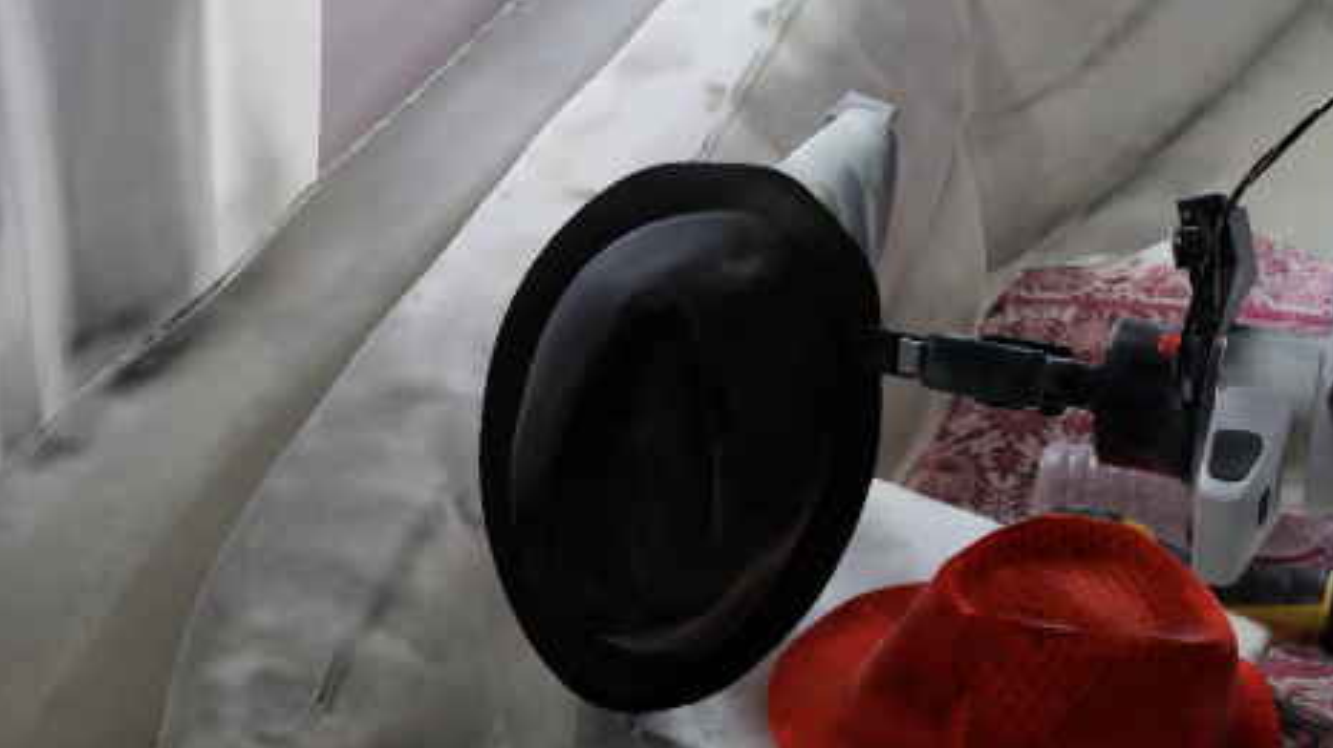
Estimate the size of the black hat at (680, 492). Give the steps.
True size ≈ 27.2 cm
Endpoints: (680, 161), (680, 707)
Size in the image = 707 - 161 = 546 px
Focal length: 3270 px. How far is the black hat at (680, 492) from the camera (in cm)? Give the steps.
Depth = focal length · true size / size in the image = 3270 · 27.2 / 546 = 162.9 cm
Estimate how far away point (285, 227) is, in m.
2.023
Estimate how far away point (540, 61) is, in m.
2.162
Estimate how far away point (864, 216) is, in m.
1.691
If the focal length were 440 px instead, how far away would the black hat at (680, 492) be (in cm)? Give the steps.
Depth = focal length · true size / size in the image = 440 · 27.2 / 546 = 21.9 cm
